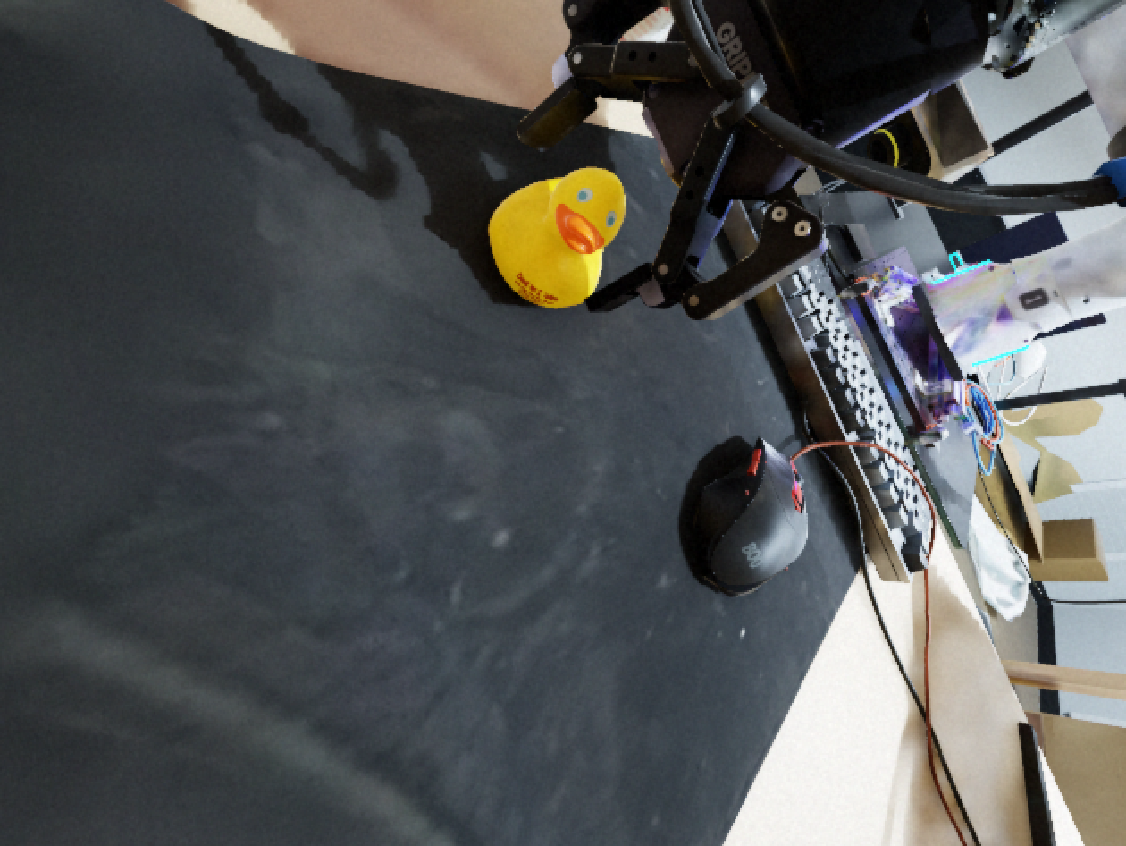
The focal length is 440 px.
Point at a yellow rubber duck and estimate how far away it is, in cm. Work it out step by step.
Location: (542, 265)
Opposite edges: (495, 262), (621, 223)
Span in the image = √((621 - 495)² + (262 - 223)²) = 132 px
True span ≈ 6.3 cm
Depth = focal length · true span / span in the image = 440 · 6.3 / 132 = 21.0 cm
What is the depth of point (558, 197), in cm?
19.2
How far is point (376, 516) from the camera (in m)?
0.145
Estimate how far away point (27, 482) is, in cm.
9.8
